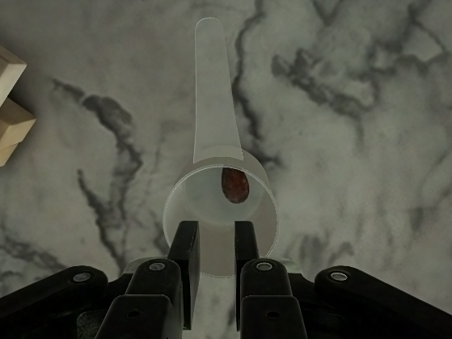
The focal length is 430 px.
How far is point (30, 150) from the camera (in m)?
0.210
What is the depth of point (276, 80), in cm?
20.2
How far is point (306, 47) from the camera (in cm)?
19.9
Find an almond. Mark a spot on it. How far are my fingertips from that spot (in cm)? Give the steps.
Where the fingertips would meet: at (216, 246), depth ≈ 15.9 cm
Almond: at (230, 184), depth ≈ 20.2 cm
Ahead = object depth - fingertip depth = 20.2 - 15.9 = 4.3 cm
Right of the fingertips ≈ 0.5 cm
Down from the fingertips ≈ -1.9 cm
Distance = √(ahead² + right² + down²) = √(4.3² + 0.5² + (-1.9)²) = 4.7 cm
